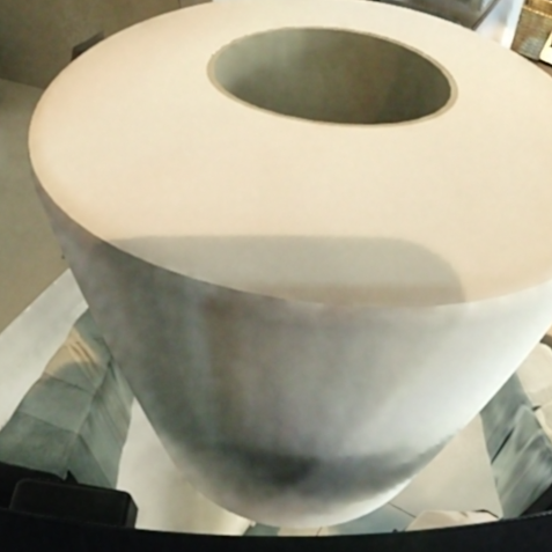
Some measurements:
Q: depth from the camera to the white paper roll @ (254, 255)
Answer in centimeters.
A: 3.8 cm or so.
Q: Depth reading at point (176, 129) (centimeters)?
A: 5.2 cm from the camera.
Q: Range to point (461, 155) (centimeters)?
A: I'd estimate 5.0 cm.
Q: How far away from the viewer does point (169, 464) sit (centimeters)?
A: The camera is 35.0 cm from point (169, 464).
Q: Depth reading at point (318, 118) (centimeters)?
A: Roughly 9.2 cm.
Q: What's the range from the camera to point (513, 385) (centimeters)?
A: Estimated at 8.4 cm.
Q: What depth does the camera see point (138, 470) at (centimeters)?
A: Estimated at 30.0 cm.
